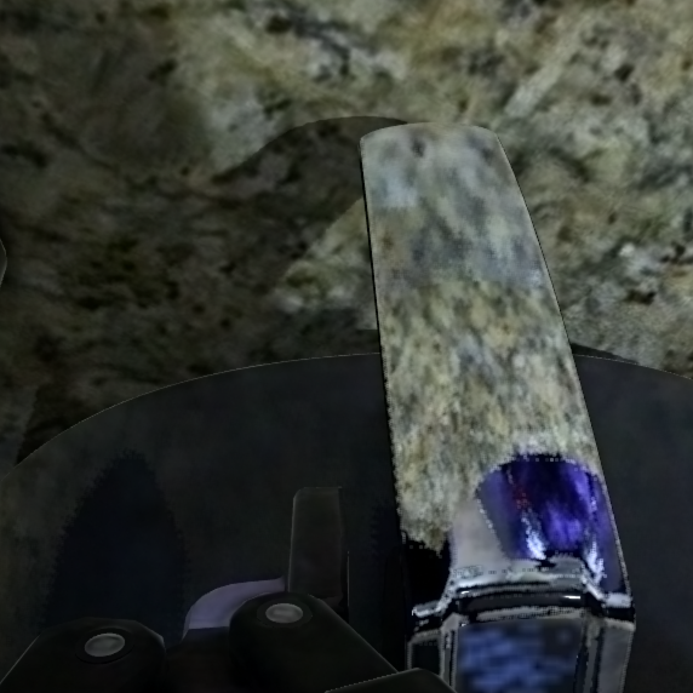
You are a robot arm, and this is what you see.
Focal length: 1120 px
### Find how much deeper pixel (643, 103) is than pixel (56, 640) in this image. Roughly is fine.
My estimate is 15cm.

### How far does the camera sit from pixel (404, 304)? Roughly is fine.
Looks like 18cm.

### Who's closer to the camera, pixel (308, 490) or pixel (324, 453)?
Pretty sure it's pixel (308, 490).

### What's the distance from my viewpoint to pixel (43, 107)? Roughly is fine.
About 26cm from the camera.

### depth from camera for pixel (210, 513)
Roughly is fine.
It's roughly 24cm from the lens.

### If I drew a straight line from pixel (56, 640) to pixel (308, 490), how long would it be? Roughly is fine.
approx 5cm

